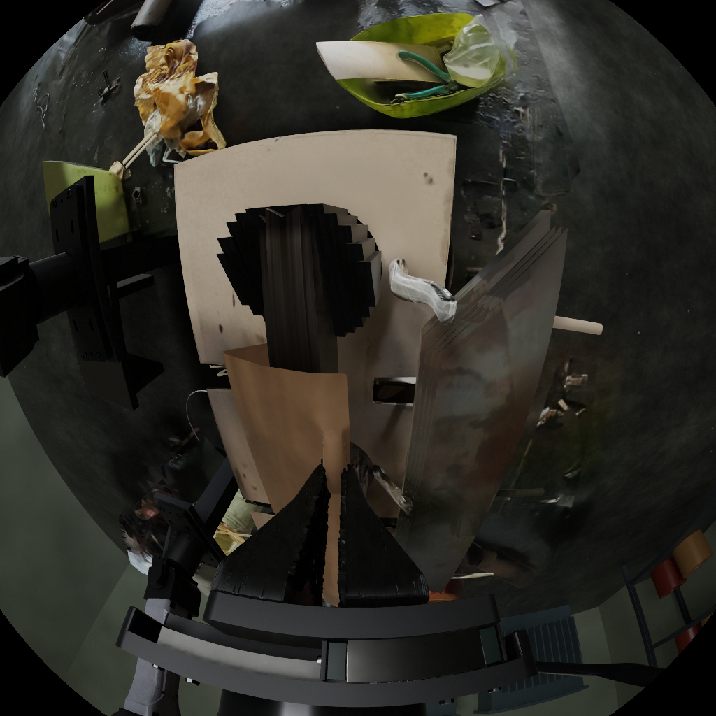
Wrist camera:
Q: Which one is closer to the lens, the dark jagged block at (354, 280) or the lime-green bowl at (440, 74), in this image?
A: dark jagged block
Q: Estimate how far from the lens the spot at pixel (488, 332) is. Give it in centimeters.
A: 16.8
Q: What's the depth to the thin grey sheet at (457, 475)? Give it in centimeters.
A: 22.0
Q: Depth to the spot at pixel (348, 292), please. Give it in centimeters.
A: 17.3
Q: The spot at pixel (387, 212) — depth? Give it in centimeters.
A: 18.5
Q: Report the depth value at the spot at pixel (376, 234). Give it in centimeters.
A: 19.2
